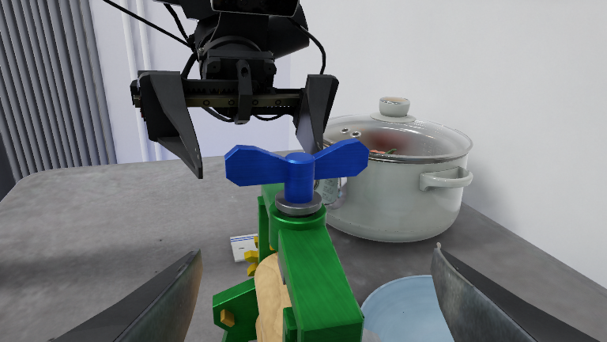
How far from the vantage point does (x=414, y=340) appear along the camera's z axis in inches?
13.75

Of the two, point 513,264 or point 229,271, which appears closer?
point 229,271

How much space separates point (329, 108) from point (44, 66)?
1306mm

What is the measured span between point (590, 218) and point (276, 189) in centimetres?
45.2

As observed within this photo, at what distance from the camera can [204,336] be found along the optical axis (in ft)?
1.148

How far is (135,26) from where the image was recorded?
1.246m

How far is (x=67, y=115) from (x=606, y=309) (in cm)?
151.5

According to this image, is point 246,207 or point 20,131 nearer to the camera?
point 246,207

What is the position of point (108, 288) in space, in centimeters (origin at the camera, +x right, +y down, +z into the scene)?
(-22.6, 13.6, 40.7)

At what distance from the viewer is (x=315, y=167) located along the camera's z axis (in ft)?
0.568

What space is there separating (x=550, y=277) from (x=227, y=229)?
446 mm

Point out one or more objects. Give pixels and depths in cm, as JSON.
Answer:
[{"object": "screw", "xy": [328, 161], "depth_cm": 17.4}]

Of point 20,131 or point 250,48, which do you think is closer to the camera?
point 250,48

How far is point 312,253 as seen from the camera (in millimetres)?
158

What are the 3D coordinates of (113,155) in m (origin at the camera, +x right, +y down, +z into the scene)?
(-0.738, -0.060, 1.365)

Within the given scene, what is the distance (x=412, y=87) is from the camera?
0.758 m

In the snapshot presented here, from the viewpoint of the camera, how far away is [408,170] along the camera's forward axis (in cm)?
44.6

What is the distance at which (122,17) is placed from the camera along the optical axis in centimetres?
122.3
